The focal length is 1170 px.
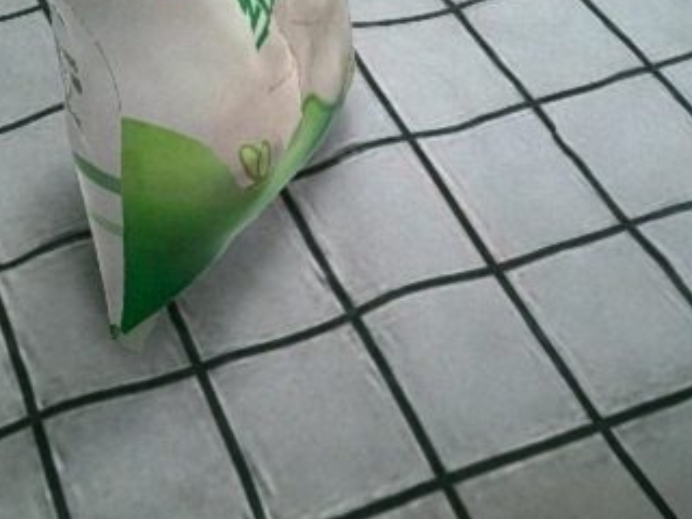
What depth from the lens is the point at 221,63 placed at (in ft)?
0.726

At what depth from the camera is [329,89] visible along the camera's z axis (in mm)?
279

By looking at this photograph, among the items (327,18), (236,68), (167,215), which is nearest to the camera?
(236,68)

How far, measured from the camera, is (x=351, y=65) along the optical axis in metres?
0.300

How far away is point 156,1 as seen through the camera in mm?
207

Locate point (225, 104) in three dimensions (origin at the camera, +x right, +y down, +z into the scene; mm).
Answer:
(-23, -30, 226)

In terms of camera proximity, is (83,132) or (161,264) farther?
(161,264)

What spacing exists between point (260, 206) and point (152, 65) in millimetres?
57

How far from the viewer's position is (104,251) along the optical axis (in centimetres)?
26.2

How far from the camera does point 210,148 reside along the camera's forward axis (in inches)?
9.13

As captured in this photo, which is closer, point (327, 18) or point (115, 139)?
point (115, 139)

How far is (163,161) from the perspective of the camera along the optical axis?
0.233 m

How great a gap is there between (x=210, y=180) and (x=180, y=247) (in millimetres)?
23

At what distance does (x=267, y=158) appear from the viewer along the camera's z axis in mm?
249

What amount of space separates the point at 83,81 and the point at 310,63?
0.058 meters

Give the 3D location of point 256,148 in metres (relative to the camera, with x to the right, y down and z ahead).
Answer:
(-0.019, -0.023, 0.242)

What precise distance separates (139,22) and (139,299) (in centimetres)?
7.6

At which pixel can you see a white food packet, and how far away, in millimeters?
[243, 98], 228 millimeters
